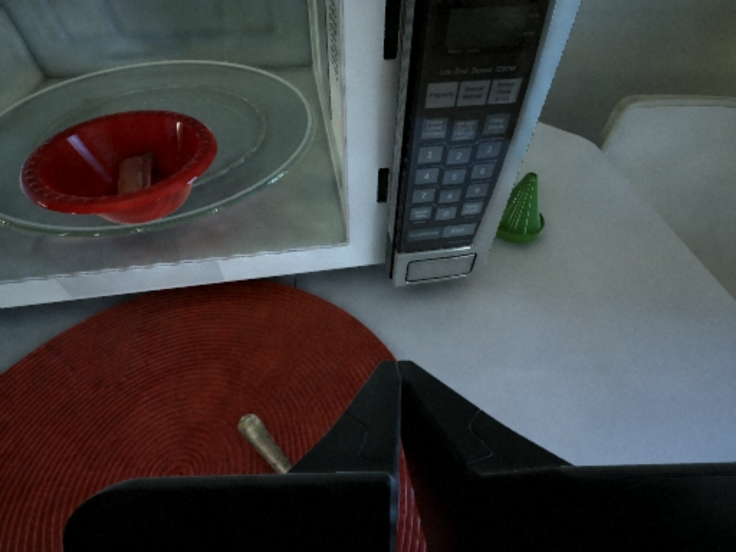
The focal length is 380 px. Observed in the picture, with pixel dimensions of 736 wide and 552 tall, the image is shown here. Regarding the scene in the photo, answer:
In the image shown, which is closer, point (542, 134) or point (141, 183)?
point (141, 183)

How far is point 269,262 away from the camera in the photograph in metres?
0.346

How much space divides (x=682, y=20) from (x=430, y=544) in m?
0.935

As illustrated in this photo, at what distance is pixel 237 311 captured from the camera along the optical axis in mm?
363

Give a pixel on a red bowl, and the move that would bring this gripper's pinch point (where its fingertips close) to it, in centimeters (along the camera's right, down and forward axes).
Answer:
(78, 173), offset (-26.3, -12.0, 22.8)

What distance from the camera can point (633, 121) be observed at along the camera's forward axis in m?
0.574

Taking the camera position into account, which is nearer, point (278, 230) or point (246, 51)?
point (278, 230)

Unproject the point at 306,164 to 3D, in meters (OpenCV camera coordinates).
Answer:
(-0.070, -0.127, 0.434)

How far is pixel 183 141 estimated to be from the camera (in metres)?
0.359

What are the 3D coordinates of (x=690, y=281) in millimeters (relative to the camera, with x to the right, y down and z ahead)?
(346, 5, 408)

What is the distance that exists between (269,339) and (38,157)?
0.780 ft

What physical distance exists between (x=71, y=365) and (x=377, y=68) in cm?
33.9

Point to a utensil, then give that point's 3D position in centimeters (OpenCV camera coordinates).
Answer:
(255, 426), at (-8.6, 11.5, 29.2)

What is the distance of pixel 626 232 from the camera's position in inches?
18.00

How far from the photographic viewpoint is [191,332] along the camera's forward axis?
34.7 centimetres

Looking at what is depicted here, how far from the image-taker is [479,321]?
0.366 m

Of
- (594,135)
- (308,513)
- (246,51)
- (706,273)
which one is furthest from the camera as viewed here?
(594,135)

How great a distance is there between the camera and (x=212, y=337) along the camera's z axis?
1.131 feet

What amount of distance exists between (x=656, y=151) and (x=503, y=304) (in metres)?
0.456
